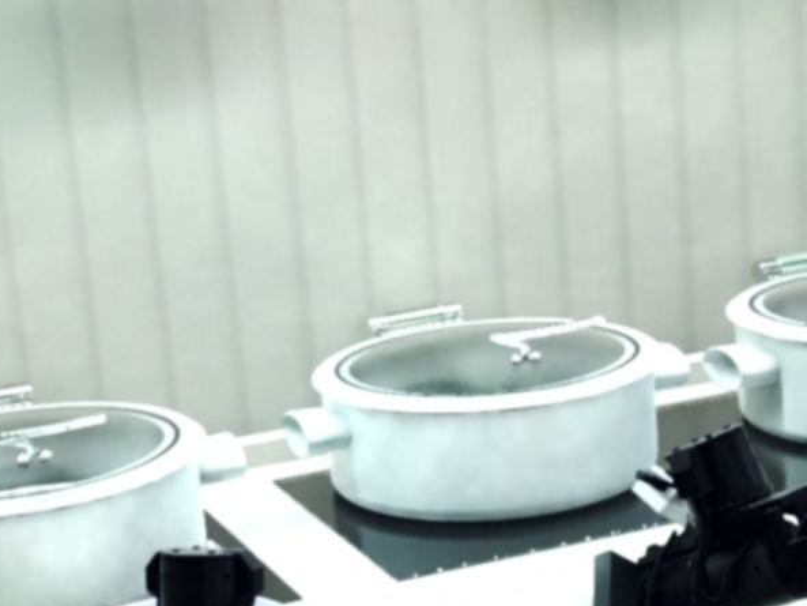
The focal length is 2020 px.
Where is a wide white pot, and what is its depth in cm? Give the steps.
Pixel: (403, 443)
Opposite edges: (322, 398), (657, 432)
Apparent span = √((657 - 322)² + (432 - 398)²) = 337 px
Actual span ≈ 31.7 cm
Depth = focal length × actual span / apparent span = 2020 × 31.7 / 337 = 190.0 cm
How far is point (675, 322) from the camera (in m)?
2.27
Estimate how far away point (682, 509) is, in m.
1.42
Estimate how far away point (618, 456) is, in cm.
186.4
